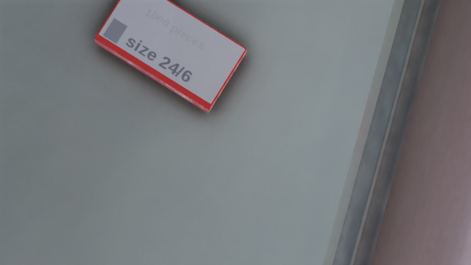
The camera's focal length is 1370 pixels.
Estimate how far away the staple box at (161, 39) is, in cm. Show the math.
Actual size ≈ 6.9 cm
Edge pixels: (112, 9), (228, 81)
Apparent size = √((228 - 112)² + (81 - 9)²) = 137 px
Distance from the camera = focal length · actual size / apparent size = 1370 · 6.9 / 137 = 69.0 cm
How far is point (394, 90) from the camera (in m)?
0.590
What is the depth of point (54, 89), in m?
0.709
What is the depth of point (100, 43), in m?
0.703
